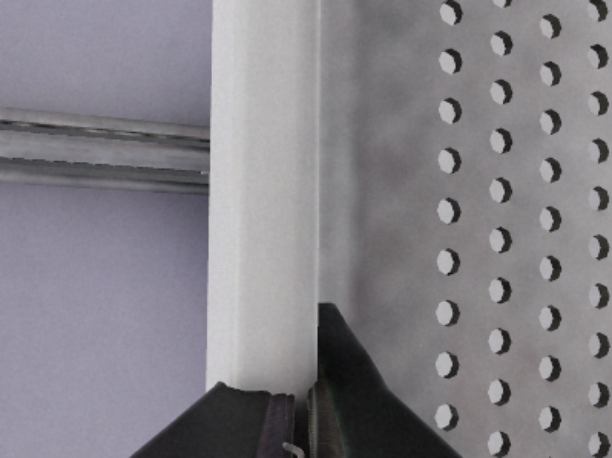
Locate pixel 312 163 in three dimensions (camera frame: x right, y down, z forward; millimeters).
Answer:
(1, -7, 116)

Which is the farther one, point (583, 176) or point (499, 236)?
point (499, 236)

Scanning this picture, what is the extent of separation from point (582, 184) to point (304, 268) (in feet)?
0.393

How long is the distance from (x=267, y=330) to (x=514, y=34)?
124mm

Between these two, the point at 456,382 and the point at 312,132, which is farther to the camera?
the point at 456,382

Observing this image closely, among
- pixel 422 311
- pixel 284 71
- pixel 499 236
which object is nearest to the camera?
pixel 284 71

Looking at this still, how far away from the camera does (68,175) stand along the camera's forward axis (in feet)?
1.959

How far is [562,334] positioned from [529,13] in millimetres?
63

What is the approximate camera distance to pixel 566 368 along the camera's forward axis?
21.5 cm

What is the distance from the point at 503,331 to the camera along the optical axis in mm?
213

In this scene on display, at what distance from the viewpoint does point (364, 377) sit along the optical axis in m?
0.114

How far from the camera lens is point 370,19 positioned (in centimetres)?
20.7

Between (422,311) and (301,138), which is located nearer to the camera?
(301,138)

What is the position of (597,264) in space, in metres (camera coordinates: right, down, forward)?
(0.057, 0.007, 0.219)

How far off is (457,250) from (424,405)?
3.0 centimetres

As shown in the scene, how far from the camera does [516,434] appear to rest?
21.0cm

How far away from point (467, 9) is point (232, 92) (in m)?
0.111

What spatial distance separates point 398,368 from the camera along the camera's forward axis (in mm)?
203

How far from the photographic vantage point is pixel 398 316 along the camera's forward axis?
20.4 cm

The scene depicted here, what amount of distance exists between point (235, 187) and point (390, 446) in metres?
0.032

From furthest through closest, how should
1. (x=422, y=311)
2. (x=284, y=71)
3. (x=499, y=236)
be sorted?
(x=499, y=236) > (x=422, y=311) > (x=284, y=71)

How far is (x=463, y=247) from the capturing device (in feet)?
0.687

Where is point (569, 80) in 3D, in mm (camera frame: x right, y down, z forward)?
(52, -29, 220)
